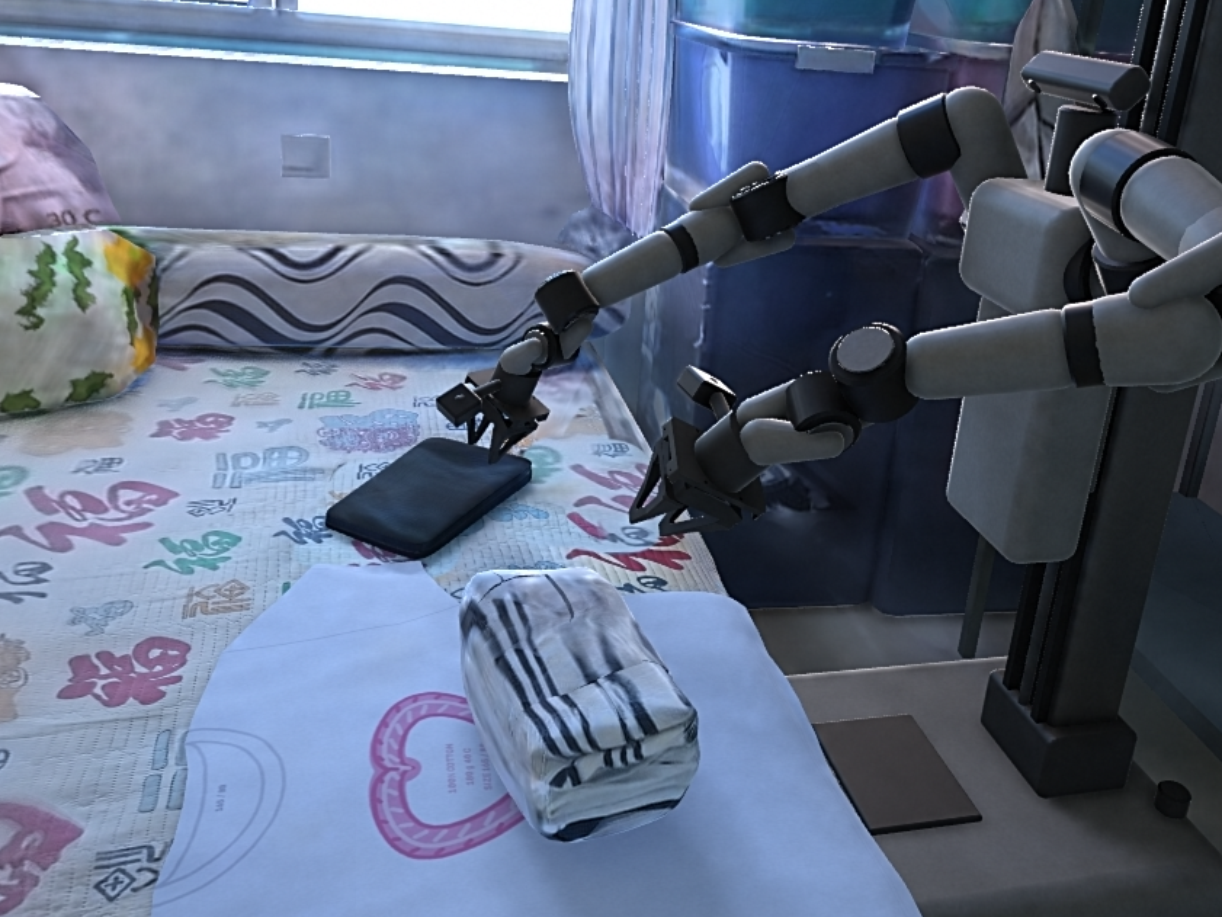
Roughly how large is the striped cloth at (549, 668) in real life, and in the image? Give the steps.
Actual span ~ 28.1 cm
Endpoints: (487, 571), (647, 823)
Span in pixels = sqrt((647 - 487)**2 + (823 - 571)**2) = 299 px
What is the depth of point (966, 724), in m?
1.532
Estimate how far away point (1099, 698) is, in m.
1.407
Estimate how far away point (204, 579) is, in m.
1.307
